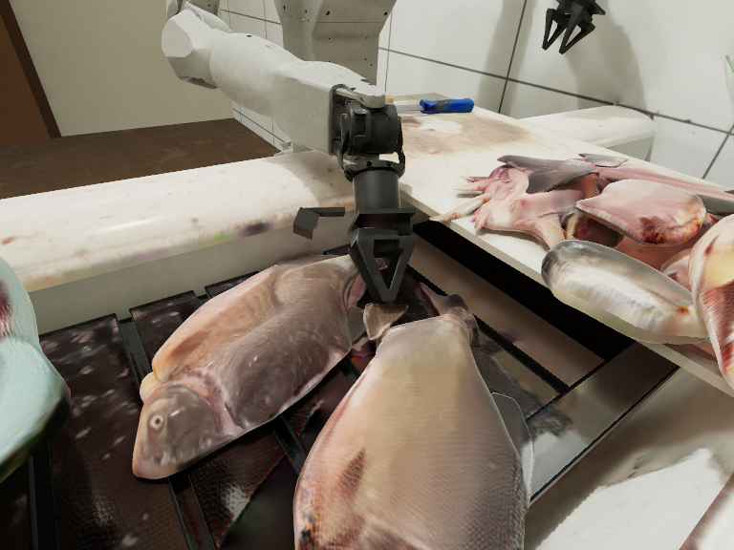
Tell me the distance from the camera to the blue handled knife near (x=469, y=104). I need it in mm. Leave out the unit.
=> 924
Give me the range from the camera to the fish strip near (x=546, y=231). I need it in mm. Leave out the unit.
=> 428
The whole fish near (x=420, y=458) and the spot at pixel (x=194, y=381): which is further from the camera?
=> spot at pixel (x=194, y=381)
